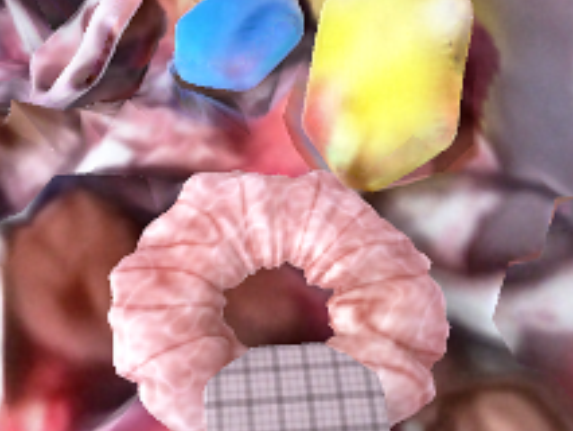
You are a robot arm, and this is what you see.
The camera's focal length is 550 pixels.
Estimate how far from the lens the yellow rounded block at 396,125 is.
167 mm.
What is the Euclidean distance between the spot at 480,297 and the yellow rounded block at 396,125?
54 mm.
Let me know the depth of the spot at 281,356.
132 mm.
Checking: how far is the spot at 480,297 from my camera right now?
165 mm.
am i right that the spot at 98,74 is further from camera than the spot at 482,36
Yes.
Would the spot at 211,354 be farther from the viewpoint than the spot at 125,195?
No.
Q: distance between the spot at 125,195 and the spot at 482,36?
116 mm.
